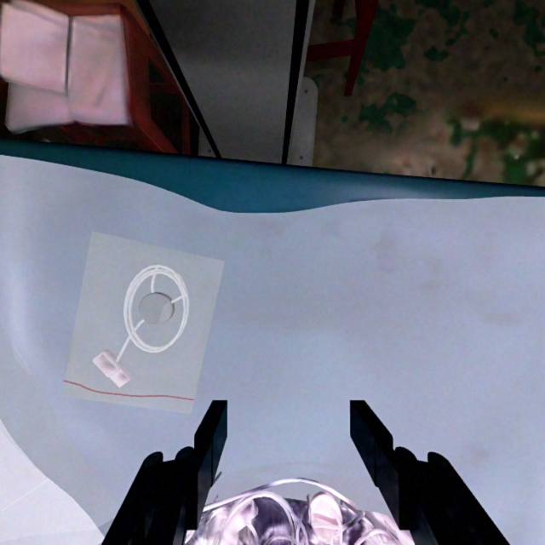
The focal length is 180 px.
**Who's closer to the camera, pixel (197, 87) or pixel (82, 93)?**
The closer one is pixel (197, 87).

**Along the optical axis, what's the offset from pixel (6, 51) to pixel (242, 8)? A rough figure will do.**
Around -0.23 m, I think.

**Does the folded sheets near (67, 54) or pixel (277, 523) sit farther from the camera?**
The folded sheets near (67, 54), I'd say.

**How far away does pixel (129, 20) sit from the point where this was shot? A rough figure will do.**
The camera is 0.47 m from pixel (129, 20).

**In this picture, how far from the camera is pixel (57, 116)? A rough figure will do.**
Roughly 0.46 m from the viewpoint.

